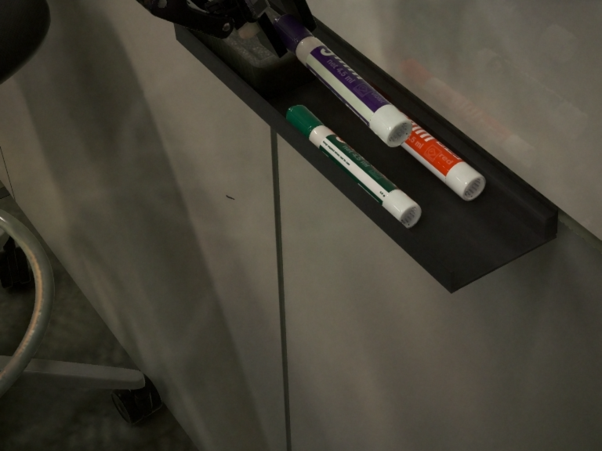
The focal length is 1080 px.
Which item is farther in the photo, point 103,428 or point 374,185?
point 103,428

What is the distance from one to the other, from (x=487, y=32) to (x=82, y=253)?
46.76 inches

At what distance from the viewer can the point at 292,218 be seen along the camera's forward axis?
94.0cm

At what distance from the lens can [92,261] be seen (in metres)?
1.652

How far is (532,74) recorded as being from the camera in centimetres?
58.1

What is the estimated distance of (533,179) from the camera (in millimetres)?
623

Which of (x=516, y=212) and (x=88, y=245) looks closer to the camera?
(x=516, y=212)

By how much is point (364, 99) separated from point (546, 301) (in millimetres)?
175

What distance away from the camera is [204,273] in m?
1.211

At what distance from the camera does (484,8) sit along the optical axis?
59.1 centimetres

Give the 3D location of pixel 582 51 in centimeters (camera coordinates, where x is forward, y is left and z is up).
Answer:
(53.9, -14.0, 8.7)

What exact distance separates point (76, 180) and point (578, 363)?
1008 mm

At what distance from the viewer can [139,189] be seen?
1289 mm

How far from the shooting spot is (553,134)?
1.929 feet

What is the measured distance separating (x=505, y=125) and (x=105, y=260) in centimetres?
104.7

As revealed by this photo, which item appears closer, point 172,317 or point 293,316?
point 293,316

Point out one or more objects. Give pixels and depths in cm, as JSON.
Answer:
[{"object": "red marker", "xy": [434, 153], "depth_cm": 65.2}, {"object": "purple cylinder", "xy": [289, 23], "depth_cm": 65.0}, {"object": "office chair", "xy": [134, 401], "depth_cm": 157.8}, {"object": "green marker", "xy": [393, 196], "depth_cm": 62.2}]

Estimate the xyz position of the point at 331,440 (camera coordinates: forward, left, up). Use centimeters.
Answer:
(109.0, -3.0, -21.7)
